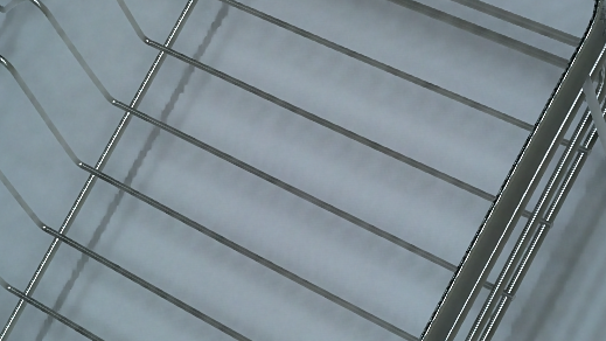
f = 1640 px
[request] Find the distance between pixel (243, 124) and the silver wire dish rack @ (475, 257). I need it in centimeters.
[reply] 21.2 centimeters.
[request] Quick check: how far is pixel (437, 299) from pixel (293, 53) (centimeters)?
[reply] 13.4 centimeters.
[request] Out of the silver wire dish rack @ (475, 257) and pixel (437, 299), which one is the farther away?
[reply] Pixel (437, 299).
[request] What is the distance between the camera and pixel (490, 250) (centimeters)?
[reply] 51.9 centimeters.
